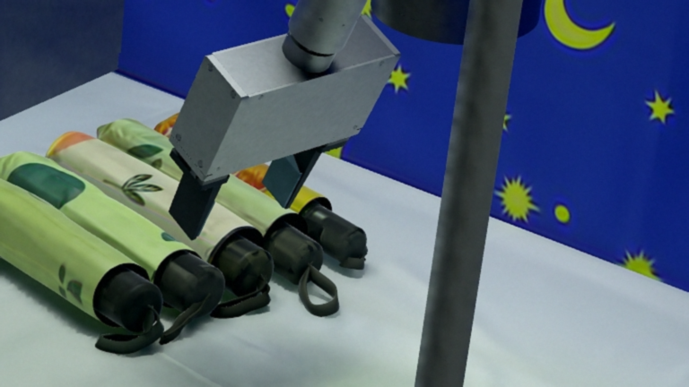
nearer item, the surface at (143, 262) vs the surface at (4, 88): surface at (4, 88)
depth to the folded umbrella at (118, 300) (metres): 1.55
camera depth of the surface at (99, 280) (metres): 1.56
distance camera to the pale green umbrella at (300, 249) (metres): 1.67
distance between the folded umbrella at (118, 300) and the surface at (106, 273) (metres): 0.03
the surface at (208, 253) distance to camera (metres): 1.64
